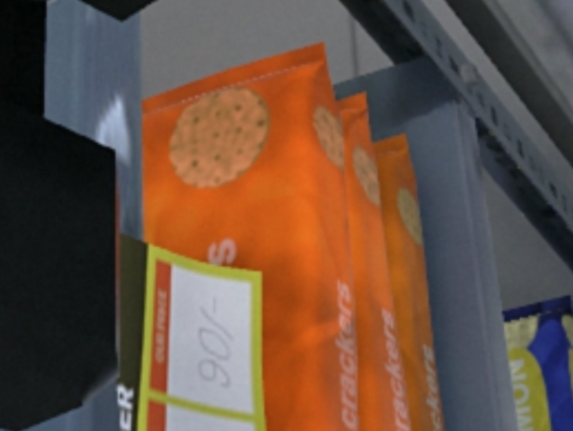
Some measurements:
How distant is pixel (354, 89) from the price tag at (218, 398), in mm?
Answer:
464 mm
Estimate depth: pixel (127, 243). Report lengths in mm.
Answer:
500 mm
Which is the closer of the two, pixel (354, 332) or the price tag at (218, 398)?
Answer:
the price tag at (218, 398)
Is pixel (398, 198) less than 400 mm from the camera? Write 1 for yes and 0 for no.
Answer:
0
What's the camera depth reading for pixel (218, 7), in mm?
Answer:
1699 mm
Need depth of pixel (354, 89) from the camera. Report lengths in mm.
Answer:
945 mm
